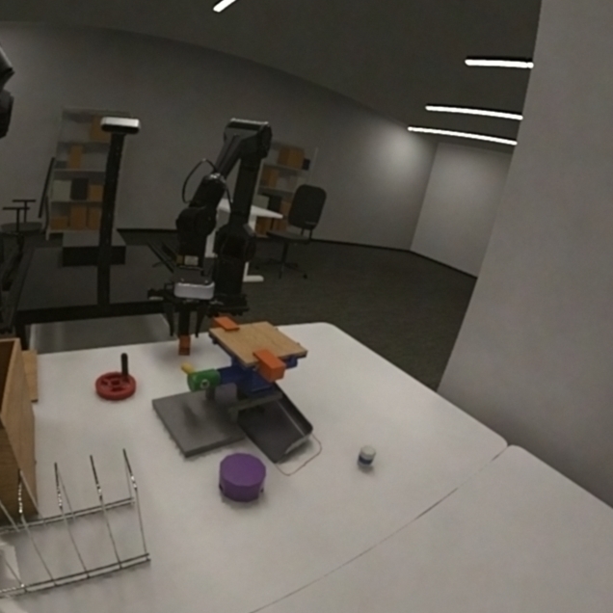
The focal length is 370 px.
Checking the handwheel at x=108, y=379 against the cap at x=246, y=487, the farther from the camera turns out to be the handwheel.
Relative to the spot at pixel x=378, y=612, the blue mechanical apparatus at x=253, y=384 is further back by two hundred fifty-five millimetres.
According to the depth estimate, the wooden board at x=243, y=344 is five hundred twenty-three millimetres from the camera.
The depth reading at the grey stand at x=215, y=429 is five hundred two millimetres.
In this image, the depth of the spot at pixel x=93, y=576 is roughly two hundred forty-eight millimetres.
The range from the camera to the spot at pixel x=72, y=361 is five hundred ninety-two millimetres.
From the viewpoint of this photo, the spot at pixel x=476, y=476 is five hundred six millimetres away.
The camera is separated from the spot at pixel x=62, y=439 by four hundred twelve millimetres.
